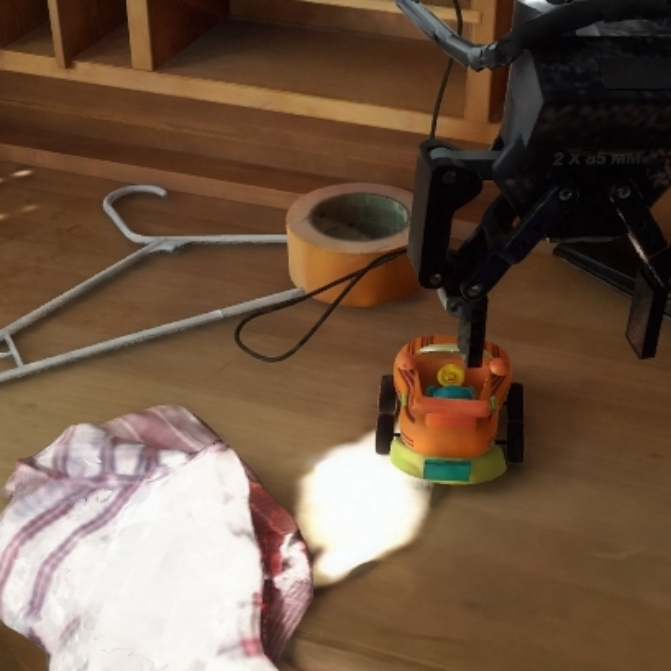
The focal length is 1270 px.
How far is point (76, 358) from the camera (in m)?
0.922
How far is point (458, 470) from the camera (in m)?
0.791
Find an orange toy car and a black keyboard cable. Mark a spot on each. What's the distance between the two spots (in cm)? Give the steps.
Orange toy car: at (456, 443), depth ≈ 78.7 cm
Black keyboard cable: at (351, 284), depth ≈ 87.9 cm
Difference in the image plane ≈ 11.8 cm
Depth difference = 87.9 − 78.7 = 9.2 cm
Total distance = √(difference in the image plane² + depth difference²) = √(11.8² + 9.2²) = 15.0 cm
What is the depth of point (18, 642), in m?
0.783
